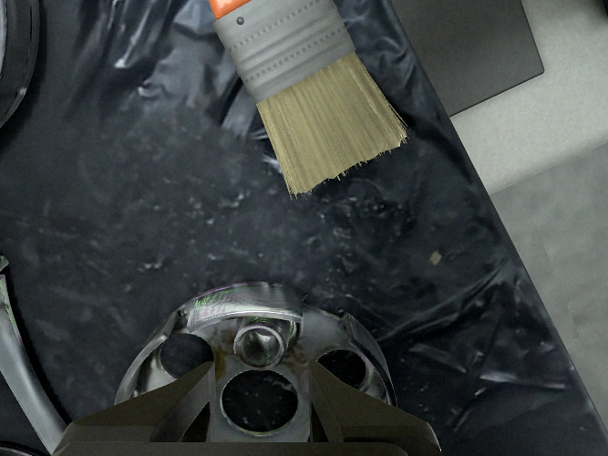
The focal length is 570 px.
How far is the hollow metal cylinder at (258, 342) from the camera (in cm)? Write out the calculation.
Physical size: about 1.9 cm
Endpoints: (235, 339), (287, 347)
Apparent size = sqrt((287 - 235)^2 + (347 - 339)^2) = 53 px
Distance from the camera = focal length * physical size / apparent size = 570 * 1.9 / 53 = 20.4 cm
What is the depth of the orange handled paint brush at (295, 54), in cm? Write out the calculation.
Physical size: about 3.7 cm
Endpoints: (241, 80), (347, 31)
Apparent size = sqrt((347 - 241)^2 + (80 - 31)^2) = 117 px
Distance from the camera = focal length * physical size / apparent size = 570 * 3.7 / 117 = 18.0 cm
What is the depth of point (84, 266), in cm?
21.8
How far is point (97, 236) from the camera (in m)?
0.215
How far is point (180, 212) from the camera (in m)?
0.212
